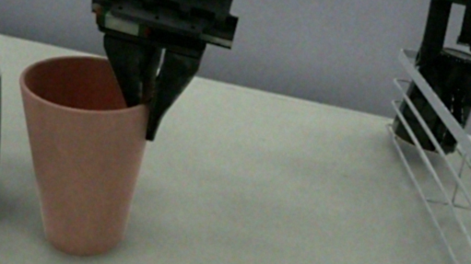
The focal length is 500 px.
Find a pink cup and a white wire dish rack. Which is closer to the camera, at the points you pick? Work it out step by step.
Pink cup: pixel (95, 169), depth ~ 31.8 cm
White wire dish rack: pixel (469, 149), depth ~ 40.2 cm
Depths: 31.8 < 40.2
Closer: pink cup
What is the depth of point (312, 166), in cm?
56.9
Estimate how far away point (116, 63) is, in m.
0.290
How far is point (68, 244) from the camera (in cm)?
35.9
